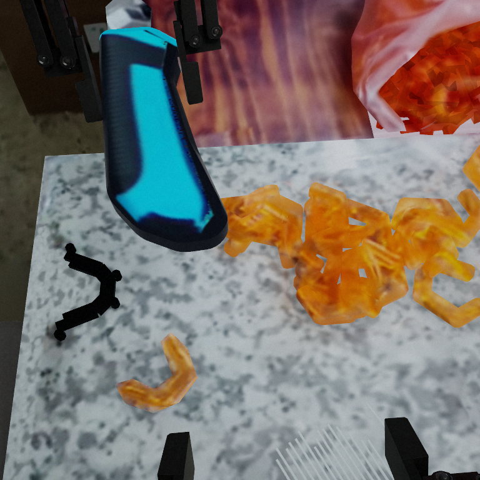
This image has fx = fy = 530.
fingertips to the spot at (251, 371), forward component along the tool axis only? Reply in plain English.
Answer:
In the pointing direction, the distance still to close between the jaws and the spot at (251, 371) is 9.3cm.
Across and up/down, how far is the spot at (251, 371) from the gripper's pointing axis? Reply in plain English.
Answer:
The alignment correction needed for the spot at (251, 371) in the end effector's frame is 1.0cm to the left and 2.8cm down.
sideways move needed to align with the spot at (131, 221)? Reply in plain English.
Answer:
The horizontal offset in the image from the tool tip to the spot at (131, 221) is 6.2cm to the left.
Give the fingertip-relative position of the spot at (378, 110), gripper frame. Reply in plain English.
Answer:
The three-part move needed to put the fingertips on the spot at (378, 110) is 7.3cm to the right, 9.7cm up and 19.9cm forward.
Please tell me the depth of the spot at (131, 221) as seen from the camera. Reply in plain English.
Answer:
Seen from the camera, the spot at (131, 221) lies at a depth of 22.4cm.
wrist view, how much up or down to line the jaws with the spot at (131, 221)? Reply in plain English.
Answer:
The up/down move of the end effector in its own frame that lines it up with the spot at (131, 221) is 5.8cm up.
